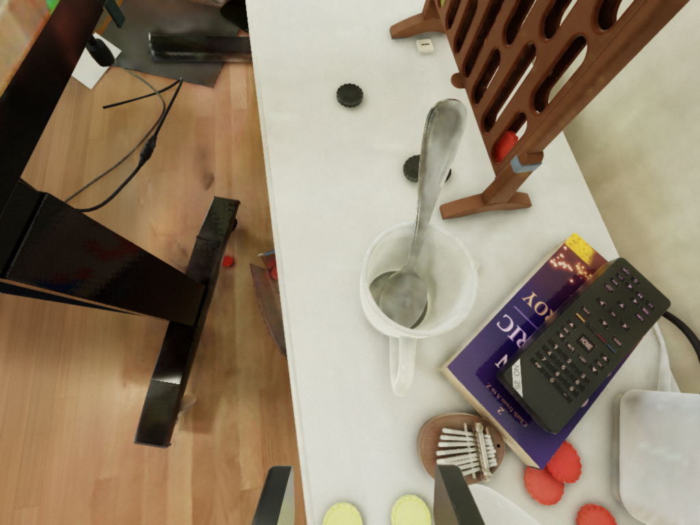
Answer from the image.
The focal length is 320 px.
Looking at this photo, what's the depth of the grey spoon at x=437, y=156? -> Around 19.9 centimetres
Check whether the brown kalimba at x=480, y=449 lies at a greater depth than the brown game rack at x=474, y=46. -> No
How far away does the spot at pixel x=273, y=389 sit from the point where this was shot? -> Around 85.9 centimetres
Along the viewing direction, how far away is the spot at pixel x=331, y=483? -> Around 26.7 centimetres
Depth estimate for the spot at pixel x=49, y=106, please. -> Around 32.4 centimetres
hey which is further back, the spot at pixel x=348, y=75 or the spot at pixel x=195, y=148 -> The spot at pixel x=195, y=148
